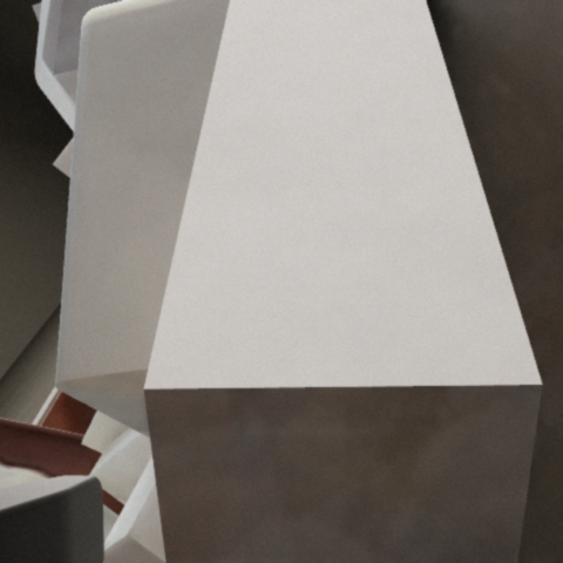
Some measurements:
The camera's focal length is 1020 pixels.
How far off is point 515,235 from the fingertips in each gripper direction, in cm? Return JSON. Positive means right and down and forward.
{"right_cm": 2.9, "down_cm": -2.9, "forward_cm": 5.9}
I'm aiming for point 160,53: left or right from here? Return JSON.
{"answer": "left"}
For the fingers to point straight at point 558,363, how much horizontal and vertical travel is needed, in cm? Return JSON. Positive means right and down.
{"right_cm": 3.7, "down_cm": -0.7}
Estimate the camera's range to point 160,53. In cm, please. Return JSON.
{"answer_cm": 37.5}
Does pointing the jaws straight at point 160,53 require an upward or a downward shift in the gripper camera image? Return JSON.
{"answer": "up"}
